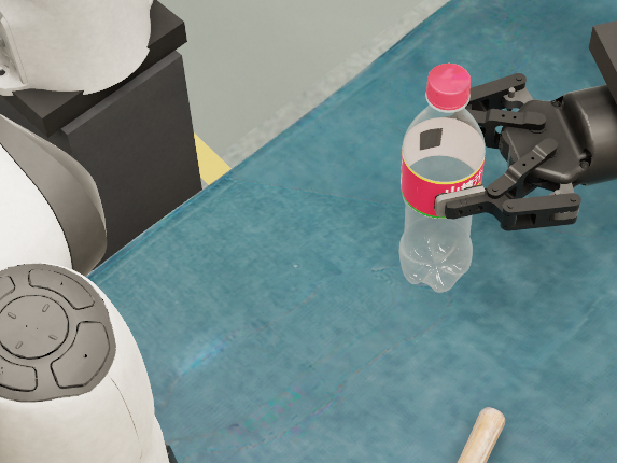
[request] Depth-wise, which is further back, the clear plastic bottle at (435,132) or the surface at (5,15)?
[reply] The surface at (5,15)
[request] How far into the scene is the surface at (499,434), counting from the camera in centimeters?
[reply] About 108.0cm
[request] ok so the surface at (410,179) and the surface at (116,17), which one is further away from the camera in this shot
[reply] The surface at (116,17)
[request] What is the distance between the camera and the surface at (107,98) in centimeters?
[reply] About 131.9cm
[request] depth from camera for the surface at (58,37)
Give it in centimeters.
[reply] About 124.6cm
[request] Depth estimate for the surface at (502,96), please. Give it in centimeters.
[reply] About 111.4cm
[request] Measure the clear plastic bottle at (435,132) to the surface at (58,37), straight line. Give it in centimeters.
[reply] About 40.0cm
